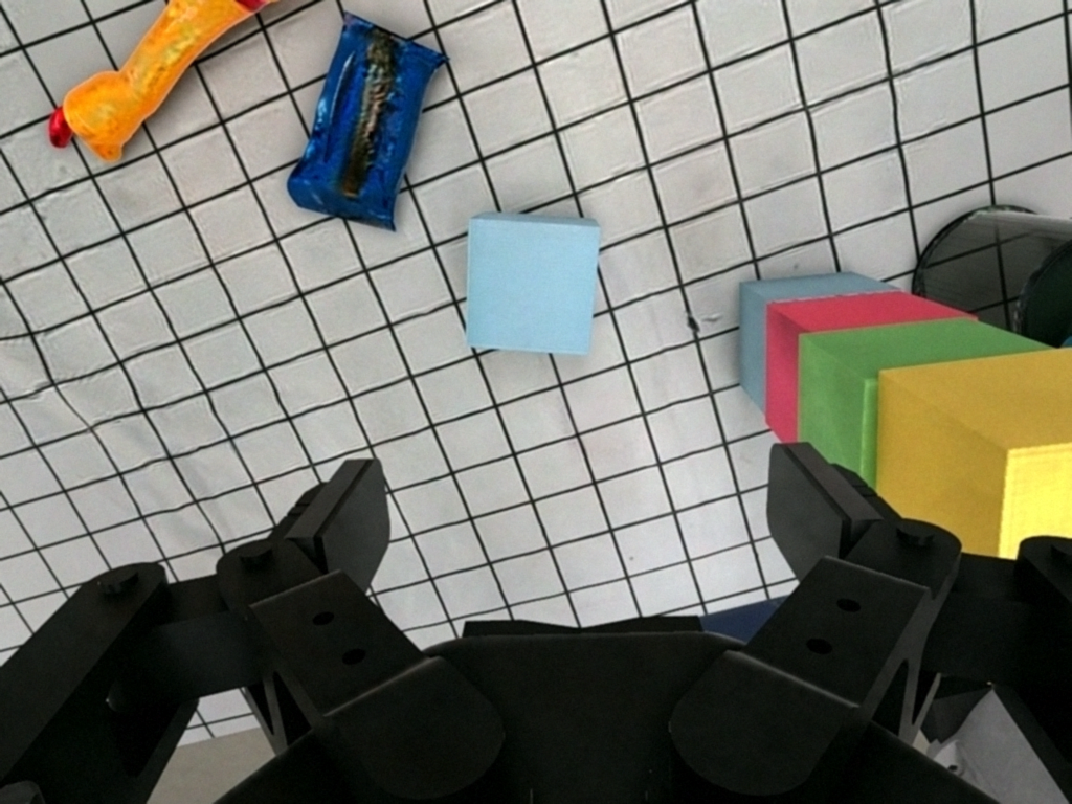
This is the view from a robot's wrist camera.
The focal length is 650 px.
the orange rubber chicken near (99,105) distance from lens ... 37.3 centimeters
real distance the light blue cube near (548,265) to the pink cube near (782,420) ... 14.9 centimeters
the light blue cube near (548,265) width ... 7.0 centimeters
sensor-to-pink cube near (782,420) distance ... 34.3 centimeters
